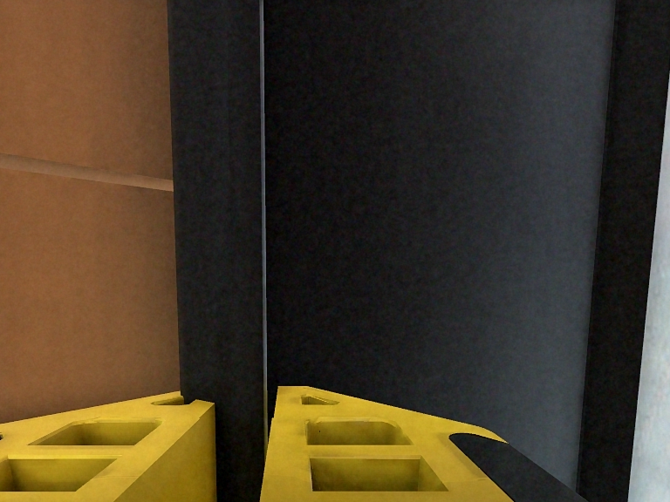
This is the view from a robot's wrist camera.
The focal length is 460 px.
What's the depth of the point at (143, 363) in this frame? Report lengths in mm. Leave out the unit.
88
The point at (607, 122) and the point at (272, 471): which one is nearer to the camera?
point at (272, 471)
What's the depth to the point at (420, 308)? Report lengths in mm. Leave out the unit.
128
What's the z-distance of the point at (309, 2) from the camera? Report lengths in mm. Leave out the unit.
90
What's the depth of the point at (385, 342) in this frame? Report lengths in mm. Leave out the unit.
118
What's the camera depth reading for the point at (550, 321)? Report lengths in mm. Leave out the unit.
199
